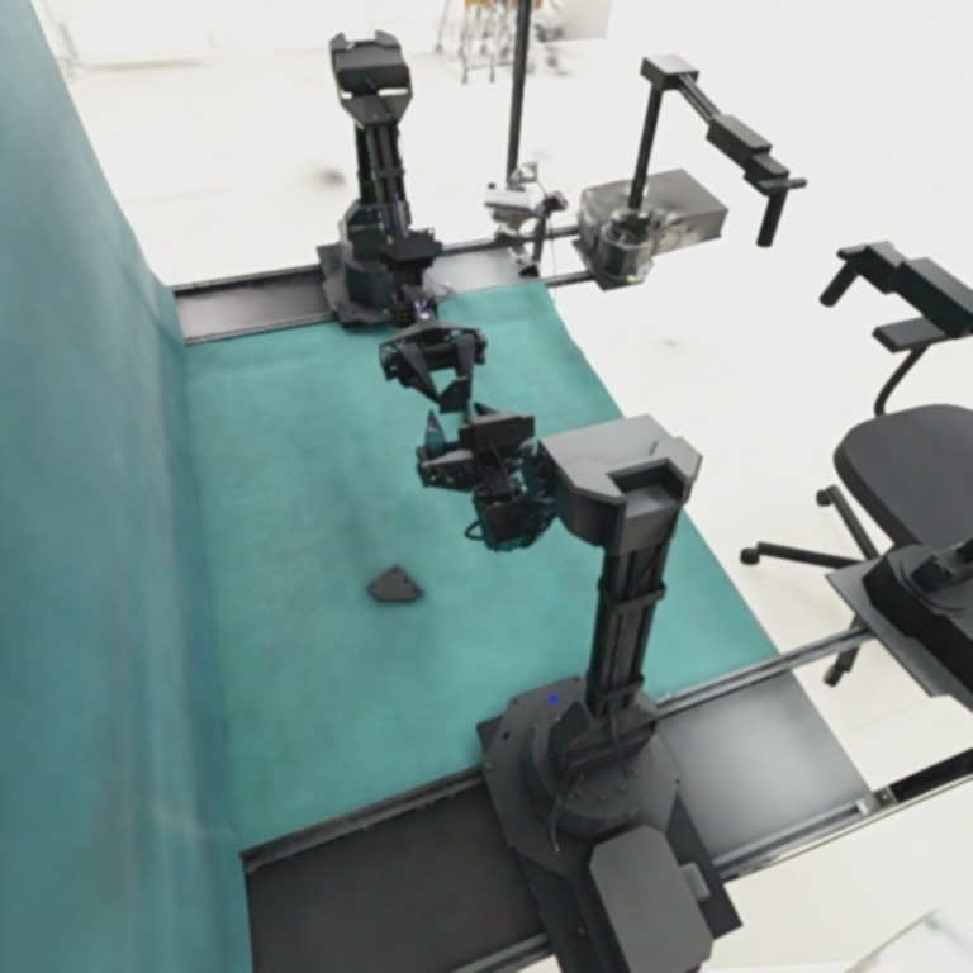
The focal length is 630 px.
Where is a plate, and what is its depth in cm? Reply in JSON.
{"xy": [384, 589], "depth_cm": 85.0}
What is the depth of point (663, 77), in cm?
102.2
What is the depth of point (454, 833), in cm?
68.1
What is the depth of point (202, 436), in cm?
101.0
